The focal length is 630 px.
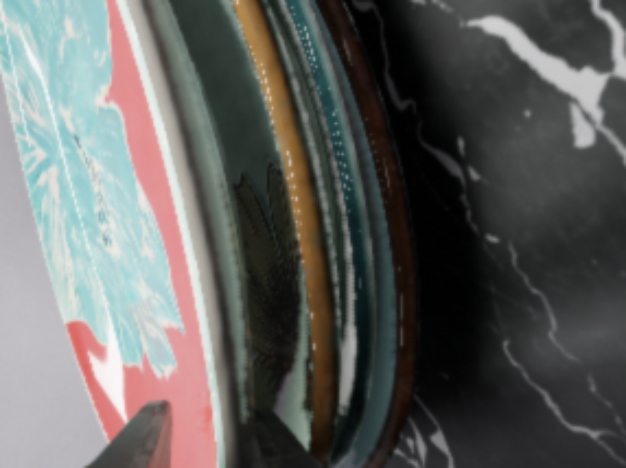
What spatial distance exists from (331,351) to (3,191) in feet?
1.524

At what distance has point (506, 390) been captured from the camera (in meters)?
0.146

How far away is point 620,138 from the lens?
10.5 centimetres

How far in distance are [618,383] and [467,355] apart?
0.037 metres

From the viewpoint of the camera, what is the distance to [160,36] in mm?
90

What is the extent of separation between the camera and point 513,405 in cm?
14.6

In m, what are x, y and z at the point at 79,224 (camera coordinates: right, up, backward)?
(-0.099, 0.004, -0.258)

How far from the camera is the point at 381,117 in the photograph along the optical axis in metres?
0.112

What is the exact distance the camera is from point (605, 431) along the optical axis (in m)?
0.127

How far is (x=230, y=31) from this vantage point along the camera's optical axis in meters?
0.136

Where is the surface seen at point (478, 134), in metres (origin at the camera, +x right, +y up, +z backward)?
(0.032, 0.020, -0.128)

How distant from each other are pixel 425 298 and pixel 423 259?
0.011m

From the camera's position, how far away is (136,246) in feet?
0.646

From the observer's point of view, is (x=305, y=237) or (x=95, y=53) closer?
(x=305, y=237)

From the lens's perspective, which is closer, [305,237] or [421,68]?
[305,237]

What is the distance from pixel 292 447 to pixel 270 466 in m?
0.011

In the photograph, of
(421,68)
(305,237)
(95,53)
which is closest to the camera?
(305,237)

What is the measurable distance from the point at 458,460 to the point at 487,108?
0.311 feet

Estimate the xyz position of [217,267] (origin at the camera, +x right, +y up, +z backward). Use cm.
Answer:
(-1.4, -0.5, -9.3)

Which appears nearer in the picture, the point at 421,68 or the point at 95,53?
the point at 421,68

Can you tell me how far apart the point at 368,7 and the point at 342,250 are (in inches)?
2.14

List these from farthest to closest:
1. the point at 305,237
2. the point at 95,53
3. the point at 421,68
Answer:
the point at 95,53, the point at 421,68, the point at 305,237

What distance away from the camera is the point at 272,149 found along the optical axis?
0.451ft
